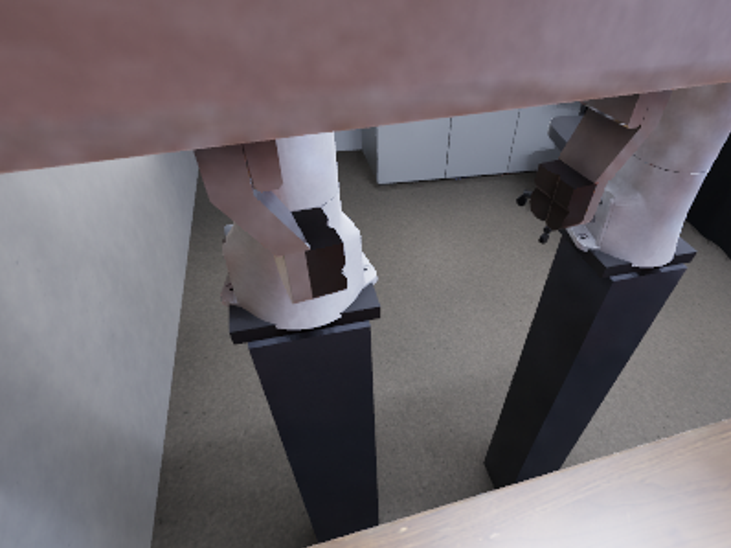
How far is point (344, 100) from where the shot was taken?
0.08 m

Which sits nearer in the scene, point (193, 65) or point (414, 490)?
point (193, 65)

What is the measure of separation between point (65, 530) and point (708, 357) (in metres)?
2.02

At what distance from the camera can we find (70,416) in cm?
96.6

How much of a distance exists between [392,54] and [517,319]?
5.753 feet

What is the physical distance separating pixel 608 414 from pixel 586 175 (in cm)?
151.6

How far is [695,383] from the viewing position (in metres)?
1.37

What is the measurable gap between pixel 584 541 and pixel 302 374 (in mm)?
368

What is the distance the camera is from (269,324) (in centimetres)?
50.8

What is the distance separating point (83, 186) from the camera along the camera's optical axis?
49.87 inches

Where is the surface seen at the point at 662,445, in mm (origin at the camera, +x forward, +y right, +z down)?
(369, 308, 177)

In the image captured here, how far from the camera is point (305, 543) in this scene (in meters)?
1.11

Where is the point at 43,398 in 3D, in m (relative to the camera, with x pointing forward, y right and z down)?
(0.899, -0.568, 0.243)

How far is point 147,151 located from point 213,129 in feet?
0.03

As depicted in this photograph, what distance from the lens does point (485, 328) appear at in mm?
1653

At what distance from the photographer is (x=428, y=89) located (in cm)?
8.1

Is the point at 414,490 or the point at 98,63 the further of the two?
the point at 414,490

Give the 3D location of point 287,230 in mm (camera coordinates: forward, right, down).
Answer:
(99, -14, -8)

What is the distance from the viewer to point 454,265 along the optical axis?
6.454ft

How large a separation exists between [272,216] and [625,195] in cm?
59.6
